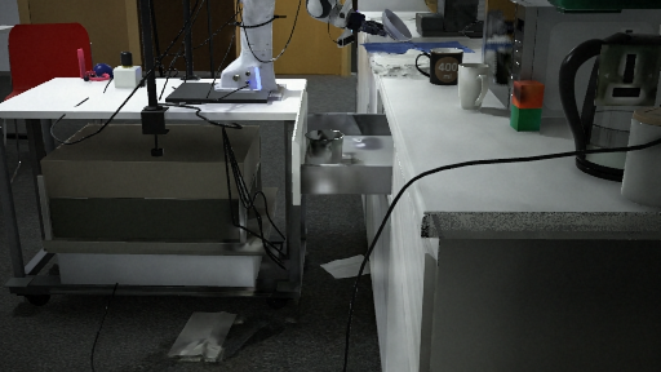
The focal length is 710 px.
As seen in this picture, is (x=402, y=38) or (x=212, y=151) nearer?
(x=212, y=151)

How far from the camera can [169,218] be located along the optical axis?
246.0 cm

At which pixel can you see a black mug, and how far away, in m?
(446, 61), 1.933 m

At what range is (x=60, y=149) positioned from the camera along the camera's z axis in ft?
8.247

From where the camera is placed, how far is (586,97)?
1230mm

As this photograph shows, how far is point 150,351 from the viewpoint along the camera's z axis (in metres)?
2.324

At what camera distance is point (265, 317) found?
2.537 meters

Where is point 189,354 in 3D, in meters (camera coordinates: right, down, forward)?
(-0.457, 0.545, 2.302)

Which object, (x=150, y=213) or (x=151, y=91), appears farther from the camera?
(x=150, y=213)

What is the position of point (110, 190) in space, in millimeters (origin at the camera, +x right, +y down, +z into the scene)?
(-750, 15, 2424)

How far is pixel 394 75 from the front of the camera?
209.9 cm

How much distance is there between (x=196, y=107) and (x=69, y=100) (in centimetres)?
48.8

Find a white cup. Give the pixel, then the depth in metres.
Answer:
(473,87), 1.660 metres

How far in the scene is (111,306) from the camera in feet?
8.540

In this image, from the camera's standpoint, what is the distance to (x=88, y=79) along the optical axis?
8.998ft

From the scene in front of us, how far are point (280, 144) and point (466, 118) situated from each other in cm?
305.5

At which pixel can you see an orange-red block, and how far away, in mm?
(533, 92), 1482 mm

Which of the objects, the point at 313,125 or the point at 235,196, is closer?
the point at 313,125

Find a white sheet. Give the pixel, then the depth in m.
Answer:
(340,269), 2.890 m

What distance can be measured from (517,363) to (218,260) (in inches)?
60.31

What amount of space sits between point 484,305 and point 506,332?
62 millimetres
